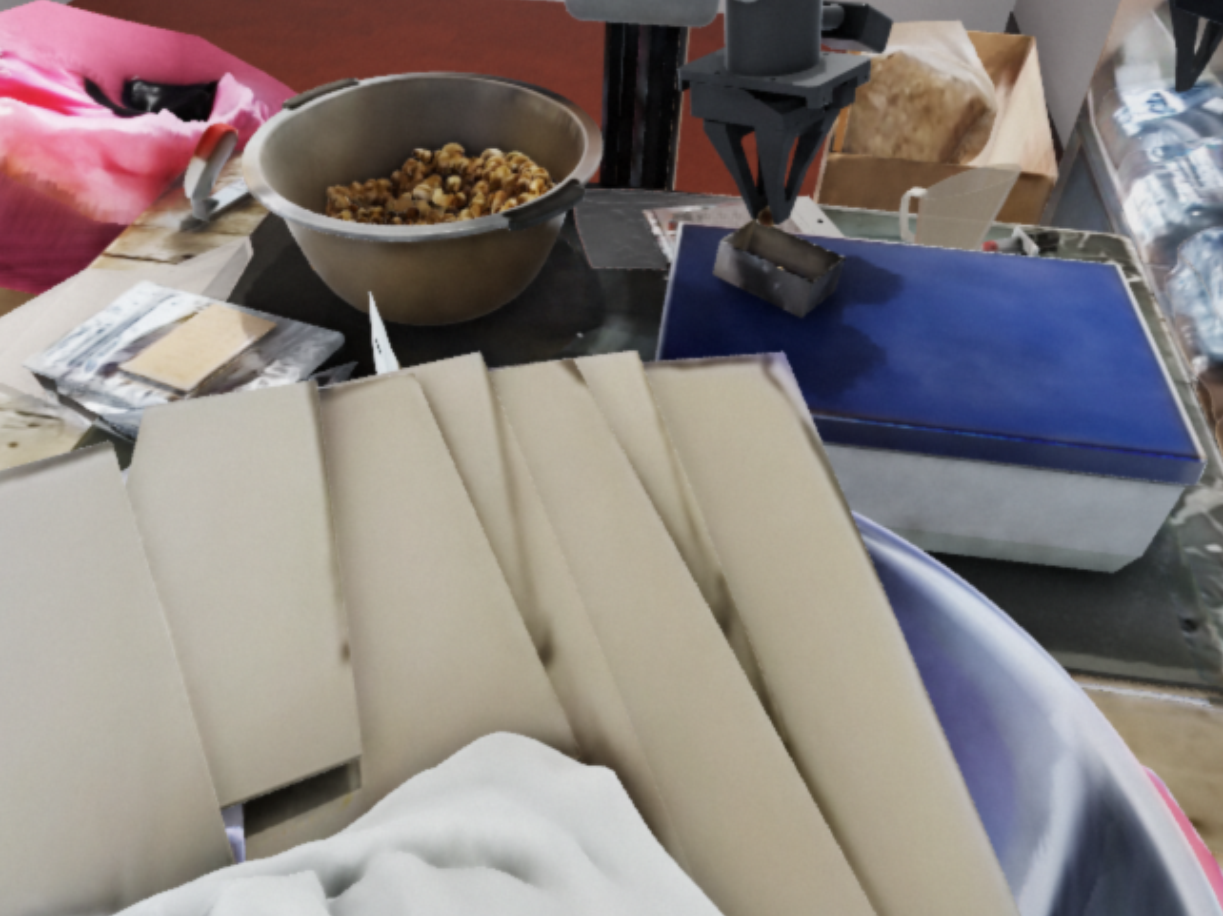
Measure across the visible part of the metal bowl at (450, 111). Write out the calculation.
Actual span ≈ 25.8 cm
Opposite edges: (255, 199), (584, 199)
Span in the image = 584 - 255 = 329 px
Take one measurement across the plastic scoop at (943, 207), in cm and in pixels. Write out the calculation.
Actual span ≈ 9.4 cm
Opposite edges: (901, 207), (1001, 207)
Span in the image = 1001 - 901 = 100 px
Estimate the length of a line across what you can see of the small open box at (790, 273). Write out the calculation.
Actual span ≈ 8.5 cm
Opposite edges: (720, 243), (832, 291)
Span in the image = √((832 - 720)² + (291 - 243)²) = 122 px
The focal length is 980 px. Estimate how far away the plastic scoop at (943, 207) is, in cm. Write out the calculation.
Distance = focal length · actual span / span in the image = 980 · 9.4 / 100 = 92.1 cm
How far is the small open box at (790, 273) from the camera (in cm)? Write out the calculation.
Distance = focal length · actual span / span in the image = 980 · 8.5 / 122 = 68.3 cm
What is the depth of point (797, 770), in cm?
32.6
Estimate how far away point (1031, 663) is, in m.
0.348
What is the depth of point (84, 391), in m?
0.809
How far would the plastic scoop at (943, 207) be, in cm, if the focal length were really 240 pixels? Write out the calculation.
Distance = focal length · actual span / span in the image = 240 · 9.4 / 100 = 22.6 cm
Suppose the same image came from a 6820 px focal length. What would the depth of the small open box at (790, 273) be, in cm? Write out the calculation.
Distance = focal length · actual span / span in the image = 6820 · 8.5 / 122 = 475.2 cm
